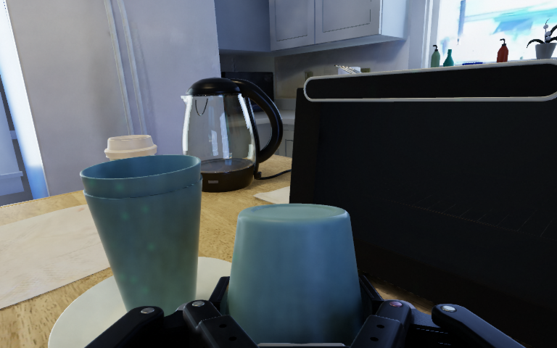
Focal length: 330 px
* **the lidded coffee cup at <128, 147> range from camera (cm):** 58.5
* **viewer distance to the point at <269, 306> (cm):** 13.0
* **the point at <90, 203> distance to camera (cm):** 23.1
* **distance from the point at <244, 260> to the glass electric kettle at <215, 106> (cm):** 52.8
